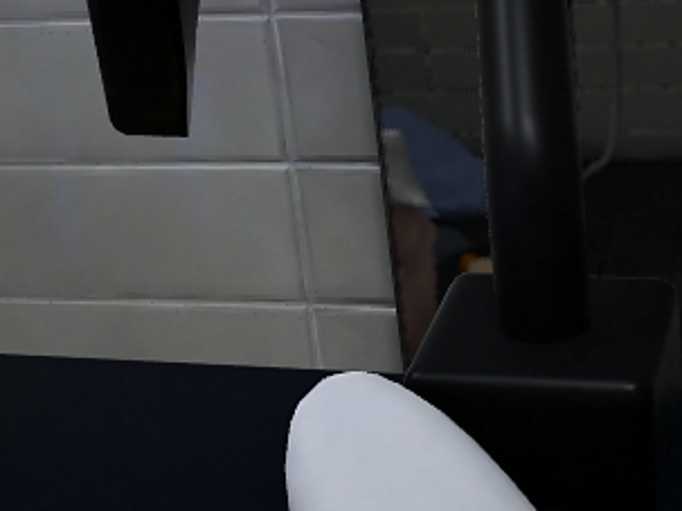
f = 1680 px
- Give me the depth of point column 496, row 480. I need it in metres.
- Approximately 0.288 m.
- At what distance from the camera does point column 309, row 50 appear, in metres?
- Approximately 0.764 m.
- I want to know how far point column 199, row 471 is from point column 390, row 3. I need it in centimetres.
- Approximately 40.7 cm.
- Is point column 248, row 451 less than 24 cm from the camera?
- Nope.
